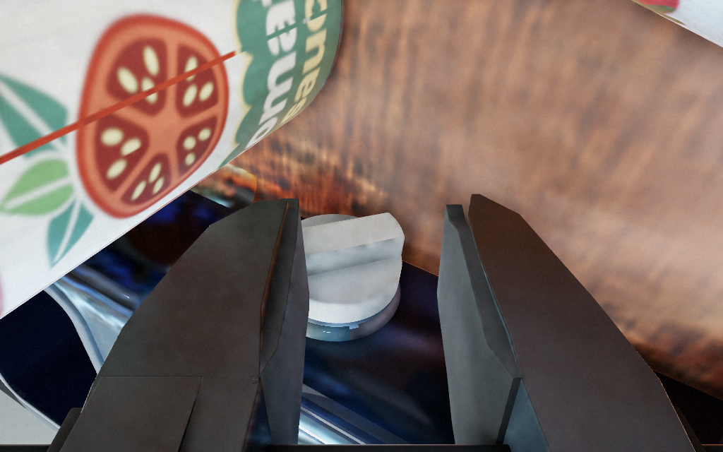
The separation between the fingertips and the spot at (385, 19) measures 4.4 centimetres.
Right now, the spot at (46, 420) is 24.0 centimetres from the gripper tips.
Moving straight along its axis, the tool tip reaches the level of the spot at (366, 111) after 2.8 centimetres.
